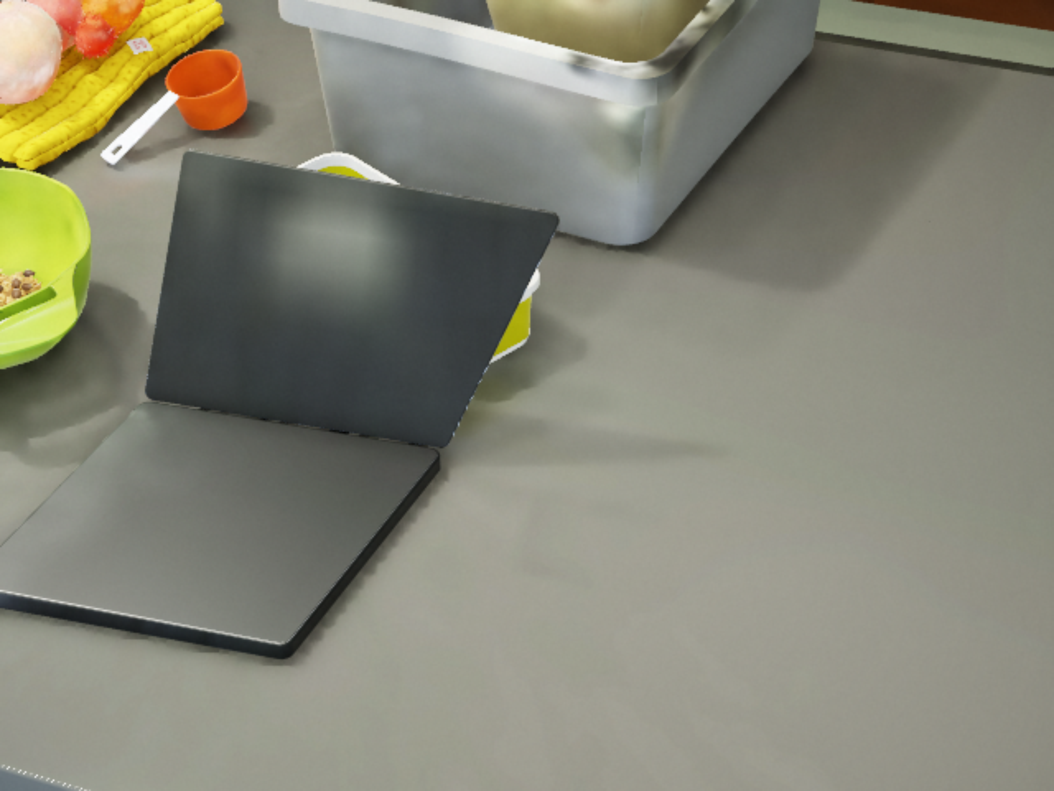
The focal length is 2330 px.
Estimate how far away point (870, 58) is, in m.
1.95
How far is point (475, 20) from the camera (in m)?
1.98
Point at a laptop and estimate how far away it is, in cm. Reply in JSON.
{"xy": [284, 325], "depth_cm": 155.1}
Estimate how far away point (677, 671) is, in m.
1.39
